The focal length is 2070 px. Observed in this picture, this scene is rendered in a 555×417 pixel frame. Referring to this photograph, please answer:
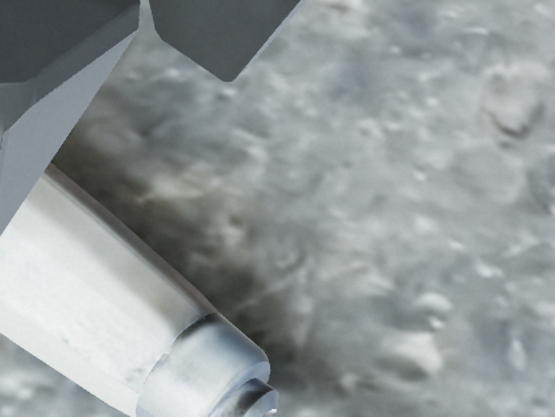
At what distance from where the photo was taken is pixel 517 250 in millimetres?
333

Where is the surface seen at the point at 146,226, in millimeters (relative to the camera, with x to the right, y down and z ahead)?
(-21, 3, 329)

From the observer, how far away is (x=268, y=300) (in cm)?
32.2

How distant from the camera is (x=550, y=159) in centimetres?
34.5

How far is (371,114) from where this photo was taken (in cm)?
34.7

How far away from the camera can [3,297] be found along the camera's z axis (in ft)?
0.963

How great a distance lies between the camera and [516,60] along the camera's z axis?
0.358 m

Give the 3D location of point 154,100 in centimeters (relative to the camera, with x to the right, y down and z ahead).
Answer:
(-2.0, -1.8, 34.5)

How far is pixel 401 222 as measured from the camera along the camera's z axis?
1.095ft

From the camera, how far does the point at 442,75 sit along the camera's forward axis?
1.161ft

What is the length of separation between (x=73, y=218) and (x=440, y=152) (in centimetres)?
7.5

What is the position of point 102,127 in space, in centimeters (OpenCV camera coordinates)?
(-2.9, -1.3, 34.0)

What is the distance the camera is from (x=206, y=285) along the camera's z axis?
1.059 feet
